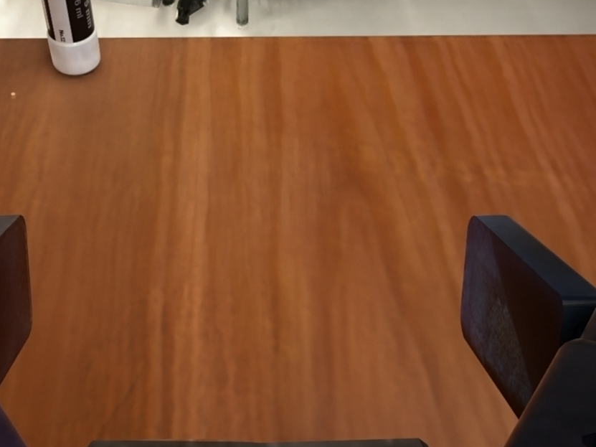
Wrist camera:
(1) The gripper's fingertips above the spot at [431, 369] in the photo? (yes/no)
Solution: yes
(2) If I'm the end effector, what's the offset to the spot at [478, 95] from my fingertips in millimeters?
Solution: right by 89 mm / up by 10 mm / forward by 147 mm
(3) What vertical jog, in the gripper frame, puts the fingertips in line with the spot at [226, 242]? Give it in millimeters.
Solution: down by 28 mm
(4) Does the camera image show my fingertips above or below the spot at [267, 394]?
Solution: above
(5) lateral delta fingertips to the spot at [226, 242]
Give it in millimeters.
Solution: left by 5 mm
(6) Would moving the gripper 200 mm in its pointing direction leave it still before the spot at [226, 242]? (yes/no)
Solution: no
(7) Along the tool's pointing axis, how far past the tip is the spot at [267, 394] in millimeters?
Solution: 50 mm
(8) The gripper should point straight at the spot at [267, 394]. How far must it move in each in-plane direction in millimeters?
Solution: right by 7 mm / down by 56 mm
